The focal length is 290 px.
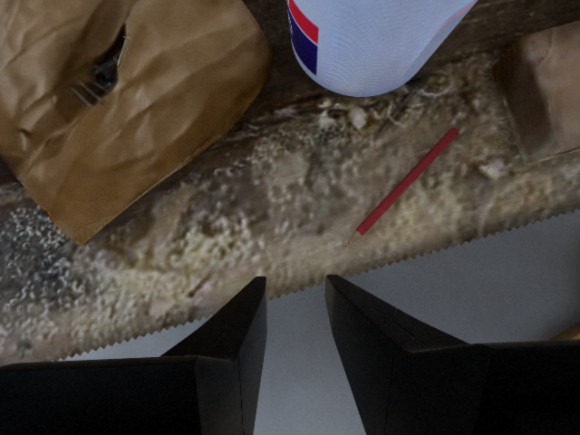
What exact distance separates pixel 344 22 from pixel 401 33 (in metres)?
0.03

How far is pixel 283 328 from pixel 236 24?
0.562ft

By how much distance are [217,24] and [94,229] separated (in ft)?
0.45

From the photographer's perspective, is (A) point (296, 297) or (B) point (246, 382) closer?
(B) point (246, 382)

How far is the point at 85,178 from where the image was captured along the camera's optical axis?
6.47 inches

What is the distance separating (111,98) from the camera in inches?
6.96

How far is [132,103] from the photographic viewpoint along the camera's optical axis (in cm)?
16.3

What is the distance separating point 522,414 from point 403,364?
0.067 feet

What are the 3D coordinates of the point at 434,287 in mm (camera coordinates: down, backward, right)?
(40, -163, 81)

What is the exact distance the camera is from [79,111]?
175 millimetres

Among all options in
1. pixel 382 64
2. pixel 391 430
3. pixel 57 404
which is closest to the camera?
pixel 57 404

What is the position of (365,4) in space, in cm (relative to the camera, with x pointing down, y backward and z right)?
(-8.9, -12.0, 3.1)

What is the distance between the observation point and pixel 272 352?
0.523ft

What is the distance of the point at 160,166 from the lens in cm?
17.1

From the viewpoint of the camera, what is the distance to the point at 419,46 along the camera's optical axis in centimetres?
14.8

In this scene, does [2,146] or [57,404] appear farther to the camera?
[2,146]

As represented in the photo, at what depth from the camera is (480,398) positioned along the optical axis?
0.04 metres

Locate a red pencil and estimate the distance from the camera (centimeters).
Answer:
(398, 189), 17.8 centimeters
